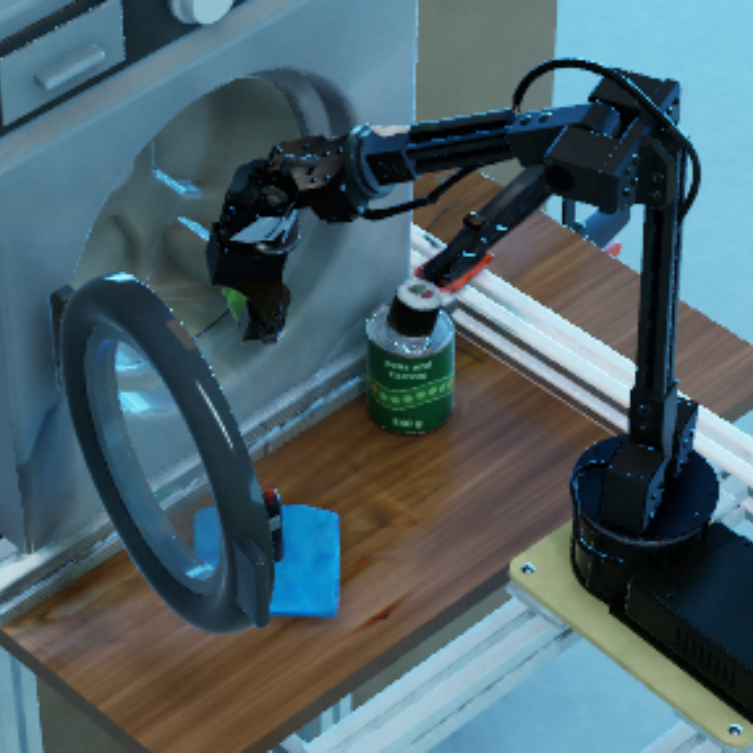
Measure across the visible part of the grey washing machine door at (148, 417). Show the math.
Real span ≈ 24.2 cm
Edges: (87, 280), (243, 629)
Apparent span = sqrt((243 - 87)^2 + (629 - 280)^2) = 382 px
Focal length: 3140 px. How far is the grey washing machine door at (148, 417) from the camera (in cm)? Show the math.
Depth = focal length * real span / apparent span = 3140 * 24.2 / 382 = 198.9 cm
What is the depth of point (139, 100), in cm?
204.8
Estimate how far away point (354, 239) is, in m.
2.294
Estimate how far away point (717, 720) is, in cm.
207.5
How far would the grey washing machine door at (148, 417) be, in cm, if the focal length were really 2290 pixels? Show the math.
Depth = focal length * real span / apparent span = 2290 * 24.2 / 382 = 145.1 cm
